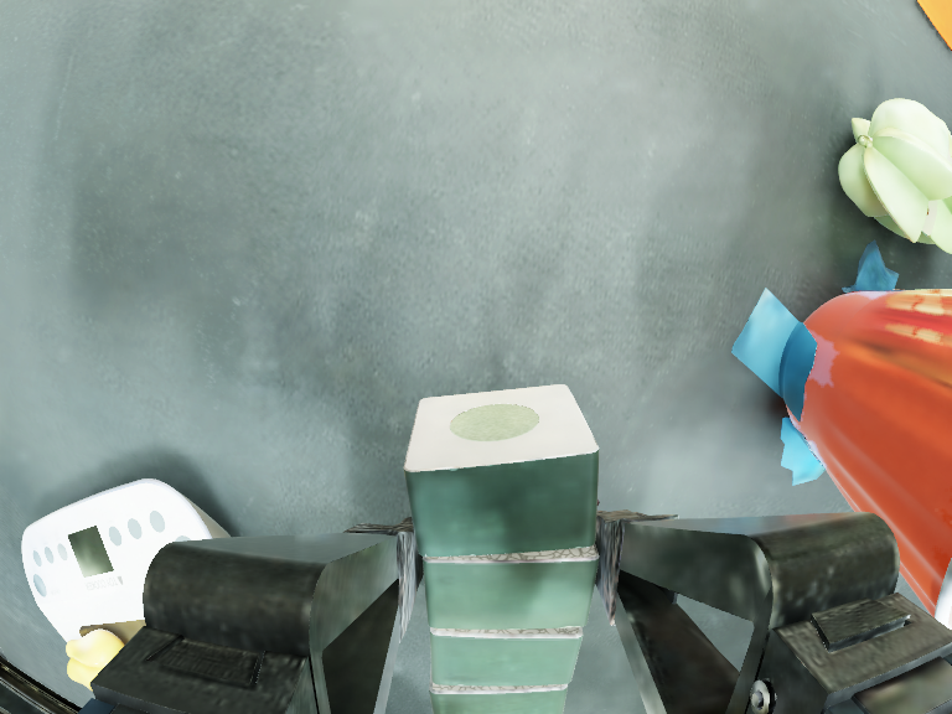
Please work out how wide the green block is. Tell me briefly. roughly 3.6 centimetres
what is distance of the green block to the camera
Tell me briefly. Around 8.9 centimetres.
